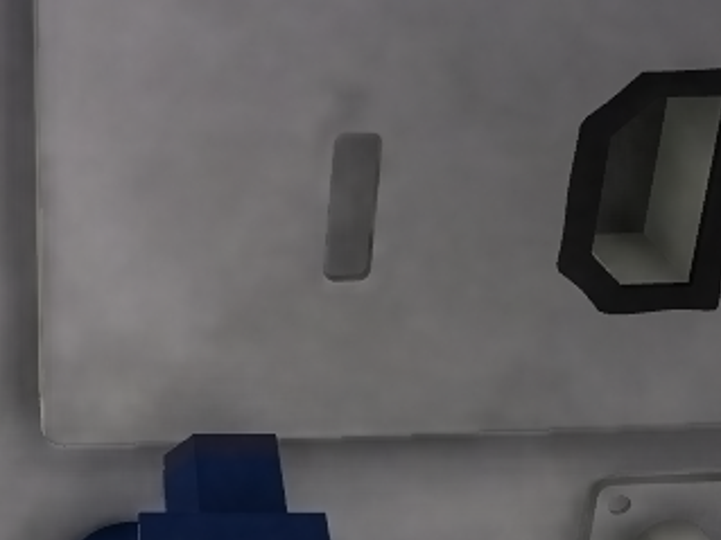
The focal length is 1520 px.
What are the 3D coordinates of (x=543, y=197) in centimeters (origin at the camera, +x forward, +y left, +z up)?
(13.8, -1.6, 0.6)

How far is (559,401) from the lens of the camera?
0.149 meters

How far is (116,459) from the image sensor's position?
15.1 cm

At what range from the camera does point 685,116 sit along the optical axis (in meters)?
0.146

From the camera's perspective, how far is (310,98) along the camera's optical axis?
0.424 ft

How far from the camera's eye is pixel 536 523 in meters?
0.166

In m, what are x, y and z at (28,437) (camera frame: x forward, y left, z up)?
(0.148, 0.033, -0.017)

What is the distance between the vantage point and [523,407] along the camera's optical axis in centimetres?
14.8

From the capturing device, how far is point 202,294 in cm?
13.5

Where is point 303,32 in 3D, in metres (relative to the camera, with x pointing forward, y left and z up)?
(0.126, 0.005, 0.020)

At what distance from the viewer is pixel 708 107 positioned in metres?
0.142

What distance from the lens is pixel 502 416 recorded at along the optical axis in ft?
0.486
